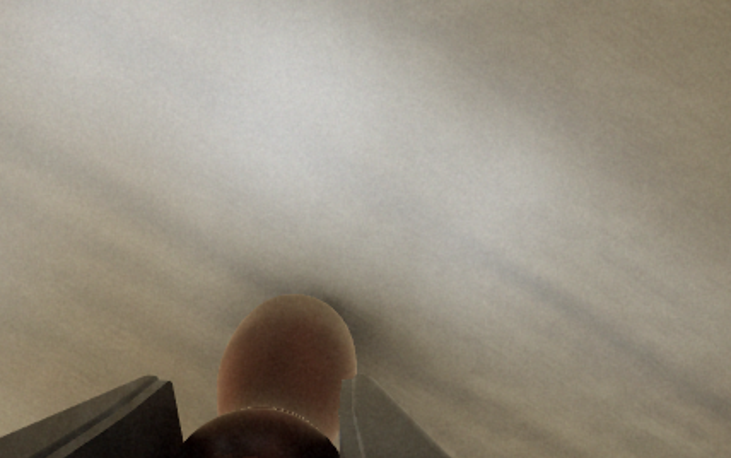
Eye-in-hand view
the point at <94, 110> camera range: 157 mm
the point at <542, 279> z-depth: 161 mm
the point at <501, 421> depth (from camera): 164 mm
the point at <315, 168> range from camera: 158 mm
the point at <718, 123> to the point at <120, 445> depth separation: 83 mm
